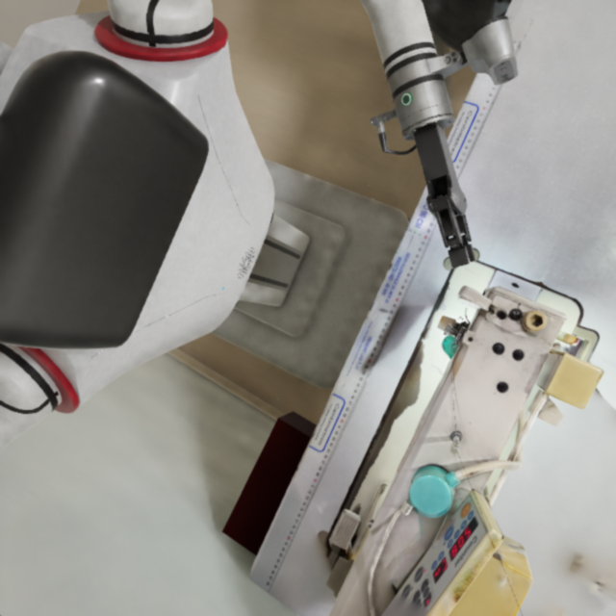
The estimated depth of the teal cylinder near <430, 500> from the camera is 49.5 centimeters.
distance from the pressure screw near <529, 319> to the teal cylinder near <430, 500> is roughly 19.5 centimeters
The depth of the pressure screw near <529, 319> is 48.5 centimeters.
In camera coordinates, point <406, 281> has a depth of 76.2 centimeters.
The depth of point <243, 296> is 107.9 centimeters.
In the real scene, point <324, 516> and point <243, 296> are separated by 47.7 centimeters, point to point.
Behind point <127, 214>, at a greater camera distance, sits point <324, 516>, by 45.7 centimeters.
